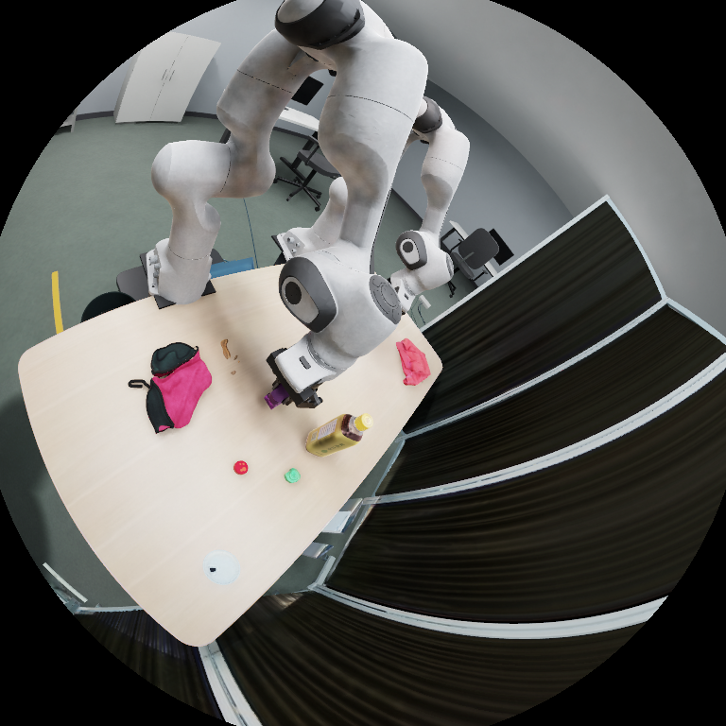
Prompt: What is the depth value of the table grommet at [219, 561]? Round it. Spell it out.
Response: thirty-five centimetres

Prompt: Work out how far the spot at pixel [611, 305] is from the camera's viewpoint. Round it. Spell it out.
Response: seventy-three centimetres

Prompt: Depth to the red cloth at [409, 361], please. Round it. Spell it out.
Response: one hundred one centimetres

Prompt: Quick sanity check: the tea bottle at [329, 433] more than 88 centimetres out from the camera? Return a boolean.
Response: false

